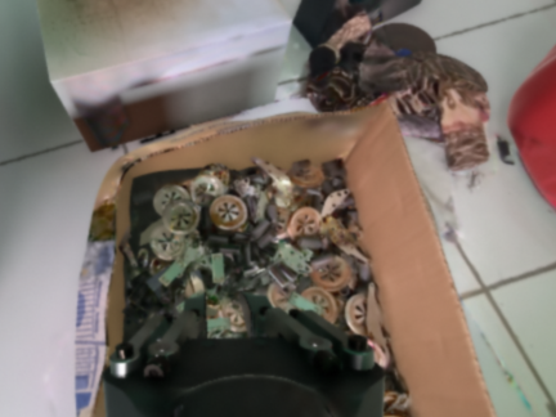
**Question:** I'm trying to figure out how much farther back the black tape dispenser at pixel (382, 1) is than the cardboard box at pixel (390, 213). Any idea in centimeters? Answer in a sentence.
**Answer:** The additional distance from the camera to the black tape dispenser at pixel (382, 1), beyond the cardboard box at pixel (390, 213), is 17 centimetres.

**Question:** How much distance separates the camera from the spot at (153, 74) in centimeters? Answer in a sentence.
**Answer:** The z-distance from the camera to the spot at (153, 74) is 35 centimetres.

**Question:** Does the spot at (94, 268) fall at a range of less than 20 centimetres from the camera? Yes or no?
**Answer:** no

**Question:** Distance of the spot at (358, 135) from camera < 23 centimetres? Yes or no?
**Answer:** no

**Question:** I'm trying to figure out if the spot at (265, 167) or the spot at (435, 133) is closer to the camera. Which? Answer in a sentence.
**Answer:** Measured from the camera, the closer of the spot at (265, 167) and the spot at (435, 133) is the spot at (265, 167).

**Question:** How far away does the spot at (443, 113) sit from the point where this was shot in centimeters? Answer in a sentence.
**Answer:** The distance between the lens and the spot at (443, 113) is 46 centimetres.

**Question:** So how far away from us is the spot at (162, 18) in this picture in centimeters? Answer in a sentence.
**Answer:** Along the camera's viewing axis, the spot at (162, 18) is 35 centimetres out.

